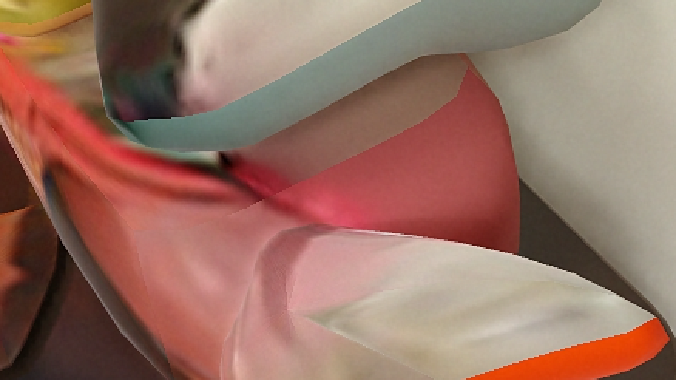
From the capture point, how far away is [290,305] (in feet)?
1.020

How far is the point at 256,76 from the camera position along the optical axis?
0.990ft

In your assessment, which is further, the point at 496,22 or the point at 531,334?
the point at 496,22

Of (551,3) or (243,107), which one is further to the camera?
(551,3)

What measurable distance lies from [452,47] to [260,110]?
0.252 ft

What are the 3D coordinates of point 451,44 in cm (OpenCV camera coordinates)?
(3.6, -4.6, 34.6)

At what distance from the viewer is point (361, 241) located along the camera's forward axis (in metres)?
0.315

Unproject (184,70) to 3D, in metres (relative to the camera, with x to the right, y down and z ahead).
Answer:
(-0.043, -0.033, 0.301)

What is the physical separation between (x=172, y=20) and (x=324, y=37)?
4.4cm

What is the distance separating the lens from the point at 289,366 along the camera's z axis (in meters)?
0.302

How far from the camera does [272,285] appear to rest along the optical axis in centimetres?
32.6

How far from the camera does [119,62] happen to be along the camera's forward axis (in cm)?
32.3

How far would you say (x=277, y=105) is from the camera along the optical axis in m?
0.311

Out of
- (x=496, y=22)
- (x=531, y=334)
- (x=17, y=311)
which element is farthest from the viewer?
(x=17, y=311)

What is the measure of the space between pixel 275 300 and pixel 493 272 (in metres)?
0.081

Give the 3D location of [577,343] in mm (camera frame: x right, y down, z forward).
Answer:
(53, 34, 244)

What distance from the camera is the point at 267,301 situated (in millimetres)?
325

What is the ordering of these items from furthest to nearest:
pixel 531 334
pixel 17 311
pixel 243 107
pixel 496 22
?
pixel 17 311 > pixel 496 22 > pixel 243 107 > pixel 531 334

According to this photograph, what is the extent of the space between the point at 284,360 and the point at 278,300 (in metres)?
0.021

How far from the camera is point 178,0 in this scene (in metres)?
0.310

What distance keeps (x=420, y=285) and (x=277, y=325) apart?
0.058 meters

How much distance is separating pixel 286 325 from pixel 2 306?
0.167 meters
